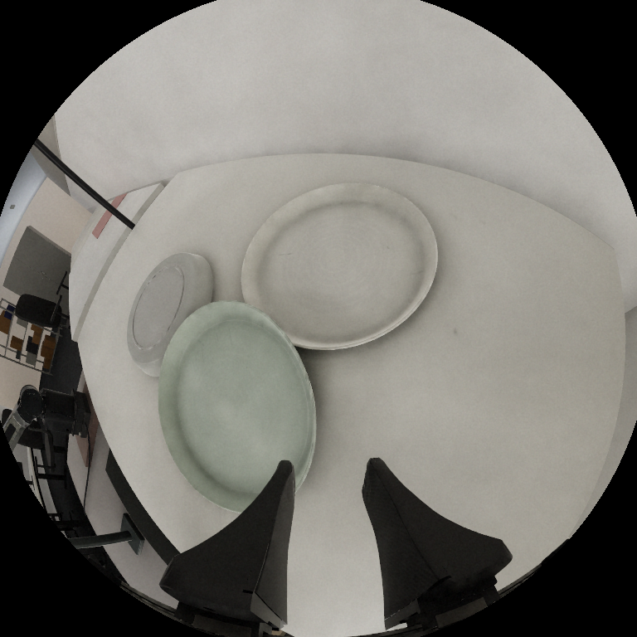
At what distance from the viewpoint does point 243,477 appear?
15.9 cm

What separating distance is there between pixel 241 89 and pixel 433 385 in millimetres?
452

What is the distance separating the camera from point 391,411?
156mm

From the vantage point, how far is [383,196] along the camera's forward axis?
212 mm

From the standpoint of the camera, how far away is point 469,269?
17.4 cm

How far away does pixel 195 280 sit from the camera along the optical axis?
0.793 ft

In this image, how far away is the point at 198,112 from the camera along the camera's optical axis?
0.898ft

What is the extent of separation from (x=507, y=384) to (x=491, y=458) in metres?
0.059

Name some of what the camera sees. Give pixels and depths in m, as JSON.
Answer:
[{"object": "white round dish", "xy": [339, 296], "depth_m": 0.198}, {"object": "green round dish", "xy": [210, 405], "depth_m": 0.188}]

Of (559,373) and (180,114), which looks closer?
(559,373)

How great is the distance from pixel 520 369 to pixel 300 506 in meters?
0.211

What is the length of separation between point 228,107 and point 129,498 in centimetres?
72.1

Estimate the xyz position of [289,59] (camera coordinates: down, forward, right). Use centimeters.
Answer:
(-31.9, 15.1, -3.6)

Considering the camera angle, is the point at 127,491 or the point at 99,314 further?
the point at 99,314

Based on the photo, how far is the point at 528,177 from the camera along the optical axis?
5.99 inches

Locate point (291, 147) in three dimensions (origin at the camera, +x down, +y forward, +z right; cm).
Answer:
(-29.0, 31.3, -4.6)

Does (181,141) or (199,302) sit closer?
(199,302)

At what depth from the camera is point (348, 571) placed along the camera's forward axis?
10.9 centimetres
